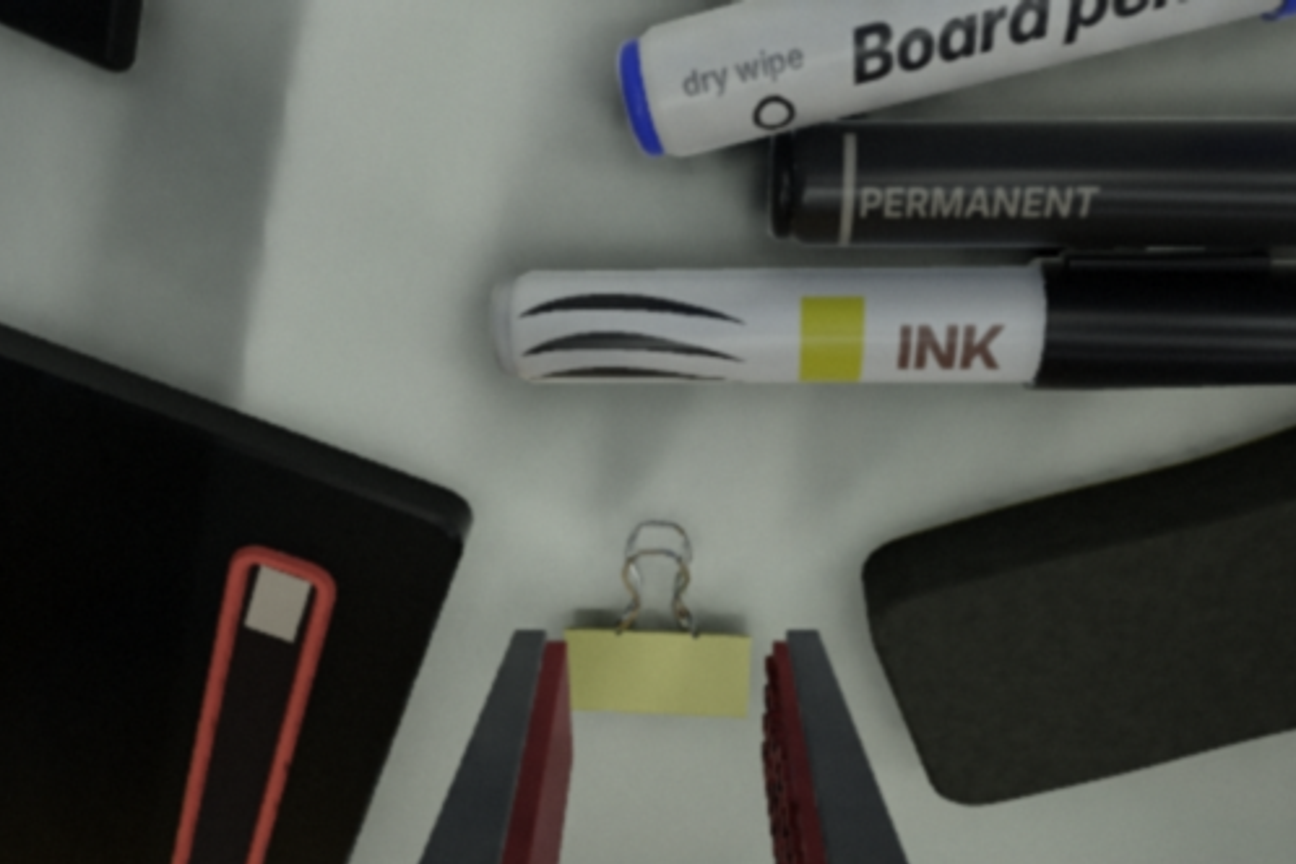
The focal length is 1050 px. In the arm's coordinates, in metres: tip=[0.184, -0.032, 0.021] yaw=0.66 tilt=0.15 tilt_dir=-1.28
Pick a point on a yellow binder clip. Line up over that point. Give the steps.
Yellow binder clip: at (644, 677)
Spot straight below the gripper: (684, 496)
Gap right in the image ≈ -0.008 m
Gap up in the image ≈ -0.038 m
Image right, in the arm's axes = (cos(yaw), sin(yaw)) = (cos(0.66), sin(0.66)) = (0.790, 0.613)
Image up, in the arm's axes = (-sin(yaw), cos(yaw)) = (-0.613, 0.790)
Move = gap right × image right + gap up × image up = -0.008 × (0.790, 0.613) + (-0.038) × (-0.613, 0.790) = (0.017, -0.035) m
Goal = tip + move = (0.184, -0.032) + (0.017, -0.035) = (0.201, -0.067) m
Distance to move = √(0.017² + (-0.035)²) = 0.039 m
Lined up to begin with (within 0.02 m)? 0.039 ≥ 0.02, so no
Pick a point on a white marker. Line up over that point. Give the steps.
White marker: at (802, 305)
Spot straight below the gripper: (684, 496)
Gap right in the image ≈ 0.018 m
Gap up in the image ≈ 0.047 m
Image right, in the arm's axes = (cos(yaw), sin(yaw)) = (cos(0.66), sin(0.66)) = (0.790, 0.613)
Image up, in the arm's axes = (-sin(yaw), cos(yaw)) = (-0.613, 0.790)
Move = gap right × image right + gap up × image up = 0.018 × (0.790, 0.613) + 0.047 × (-0.613, 0.790) = (-0.015, 0.048) m
Goal = tip + move = (0.184, -0.032) + (-0.015, 0.048) = (0.169, 0.016) m
Distance to move = √((-0.015)² + 0.048²) = 0.050 m
Lined up to begin with (within 0.02 m)? 0.050 ≥ 0.02, so no
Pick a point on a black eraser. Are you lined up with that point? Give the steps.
Black eraser: at (1099, 584)
Spot straight below the gripper: (684, 496)
Gap right in the image ≈ 0.073 m
Gap up in the image ≈ -0.002 m
Image right, in the arm's axes = (cos(yaw), sin(yaw)) = (cos(0.66), sin(0.66)) = (0.790, 0.613)
Image up, in the arm's axes = (-sin(yaw), cos(yaw)) = (-0.613, 0.790)
Move = gap right × image right + gap up × image up = 0.073 × (0.790, 0.613) + (-0.002) × (-0.613, 0.790) = (0.059, 0.043) m
Goal = tip + move = (0.184, -0.032) + (0.059, 0.043) = (0.243, 0.011) m
Distance to move = √(0.059² + 0.043²) = 0.073 m
Lined up (within 0.02 m)? 0.073 ≥ 0.02, so no
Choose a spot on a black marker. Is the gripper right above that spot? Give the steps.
Black marker: at (1057, 162)
Spot straight below the gripper: (684, 496)
Gap right in the image ≈ 0.052 m
Gap up in the image ≈ 0.069 m
Image right, in the arm's axes = (cos(yaw), sin(yaw)) = (cos(0.66), sin(0.66)) = (0.790, 0.613)
Image up, in the arm's axes = (-sin(yaw), cos(yaw)) = (-0.613, 0.790)
Move = gap right × image right + gap up × image up = 0.052 × (0.790, 0.613) + 0.069 × (-0.613, 0.790) = (-0.001, 0.086) m
Goal = tip + move = (0.184, -0.032) + (-0.001, 0.086) = (0.183, 0.054) m
Distance to move = √((-0.001)² + 0.086²) = 0.086 m
Lined up (within 0.02 m)? 0.086 ≥ 0.02, so no
